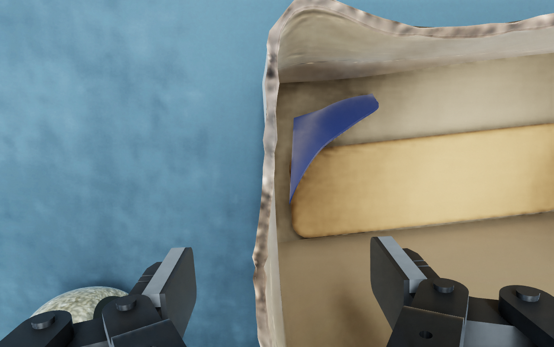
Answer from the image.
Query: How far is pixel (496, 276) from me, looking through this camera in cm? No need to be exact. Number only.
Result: 23
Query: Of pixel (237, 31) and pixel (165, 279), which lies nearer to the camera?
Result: pixel (165, 279)
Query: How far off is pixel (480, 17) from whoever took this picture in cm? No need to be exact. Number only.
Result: 27
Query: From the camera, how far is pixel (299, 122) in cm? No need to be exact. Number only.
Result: 26
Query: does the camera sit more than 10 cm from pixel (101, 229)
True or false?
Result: true
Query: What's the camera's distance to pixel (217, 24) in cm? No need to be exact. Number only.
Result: 27
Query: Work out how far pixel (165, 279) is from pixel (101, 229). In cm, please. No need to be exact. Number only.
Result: 20
